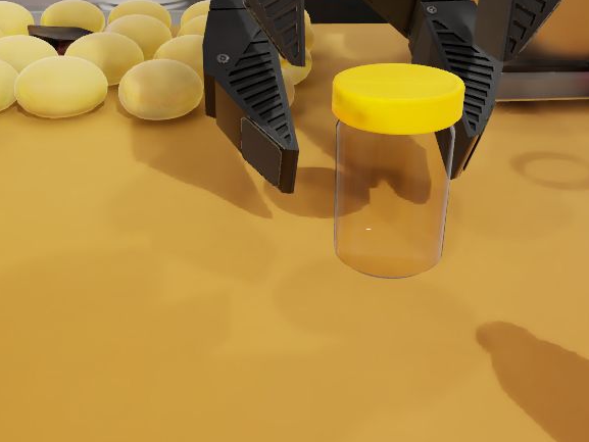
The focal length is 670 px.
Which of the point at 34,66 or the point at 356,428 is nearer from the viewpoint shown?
the point at 356,428

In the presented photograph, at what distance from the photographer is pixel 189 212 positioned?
28.8cm

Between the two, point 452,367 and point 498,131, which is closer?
point 452,367

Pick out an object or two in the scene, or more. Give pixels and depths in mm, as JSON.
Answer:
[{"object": "pale yellow ball", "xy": [66, 95], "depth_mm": 384}, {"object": "yellow capped jar", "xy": [388, 190], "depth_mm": 221}]

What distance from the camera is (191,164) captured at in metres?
0.333

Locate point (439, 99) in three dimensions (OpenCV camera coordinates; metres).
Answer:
(0.045, -0.038, 0.207)

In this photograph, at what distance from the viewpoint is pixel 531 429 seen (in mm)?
177

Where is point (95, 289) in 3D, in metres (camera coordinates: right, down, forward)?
(-0.070, 0.024, 0.238)

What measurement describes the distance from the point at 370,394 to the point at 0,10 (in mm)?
494

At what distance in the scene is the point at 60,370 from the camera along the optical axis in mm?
200

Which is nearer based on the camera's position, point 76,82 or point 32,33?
point 76,82

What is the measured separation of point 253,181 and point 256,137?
0.073m

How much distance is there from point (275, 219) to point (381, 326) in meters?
0.082

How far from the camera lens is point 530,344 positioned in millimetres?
207

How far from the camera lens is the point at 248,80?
9.96 inches

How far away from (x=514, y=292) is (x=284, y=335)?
8.3 centimetres

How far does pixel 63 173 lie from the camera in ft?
1.071

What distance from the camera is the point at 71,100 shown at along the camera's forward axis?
386 mm
